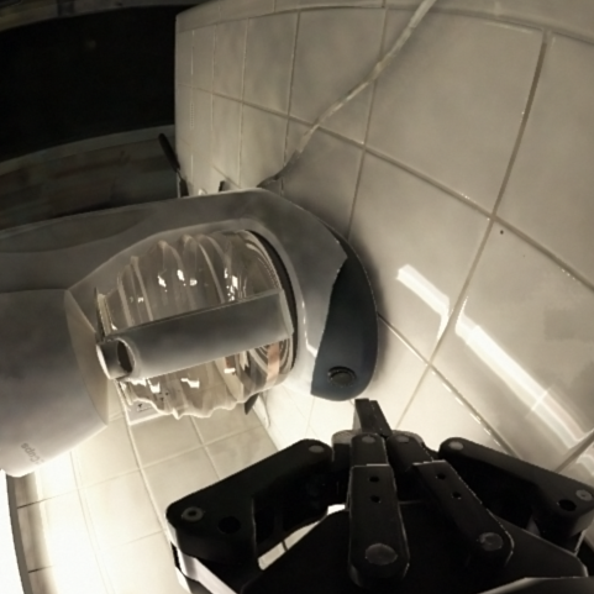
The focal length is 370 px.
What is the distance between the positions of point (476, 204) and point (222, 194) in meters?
0.218

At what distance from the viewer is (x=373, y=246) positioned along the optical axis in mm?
267

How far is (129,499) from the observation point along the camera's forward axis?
0.461m

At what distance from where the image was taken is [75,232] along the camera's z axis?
25.8 cm

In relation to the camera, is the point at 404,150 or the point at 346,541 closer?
the point at 346,541

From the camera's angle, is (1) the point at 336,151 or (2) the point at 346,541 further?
(1) the point at 336,151

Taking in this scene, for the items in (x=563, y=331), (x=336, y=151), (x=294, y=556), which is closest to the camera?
(x=294, y=556)

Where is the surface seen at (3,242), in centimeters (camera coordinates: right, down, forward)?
(-22.4, -4.9, 22.2)

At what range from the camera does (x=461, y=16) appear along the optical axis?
148mm

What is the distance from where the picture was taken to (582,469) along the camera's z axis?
14.2cm

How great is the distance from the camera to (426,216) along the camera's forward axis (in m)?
0.216

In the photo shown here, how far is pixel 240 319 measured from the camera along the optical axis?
193 mm

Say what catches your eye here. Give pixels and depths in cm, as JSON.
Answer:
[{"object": "power cord", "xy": [383, 64], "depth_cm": 19.0}, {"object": "glass coffee carafe", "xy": [216, 316], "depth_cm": 19.1}]

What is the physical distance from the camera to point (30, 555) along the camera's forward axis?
34.9 centimetres

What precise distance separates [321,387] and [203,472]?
13.16 inches

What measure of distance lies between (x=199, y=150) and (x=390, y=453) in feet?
1.913

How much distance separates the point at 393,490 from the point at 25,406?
228mm

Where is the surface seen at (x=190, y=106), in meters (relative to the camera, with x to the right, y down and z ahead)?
(-0.179, -0.331, 0.569)
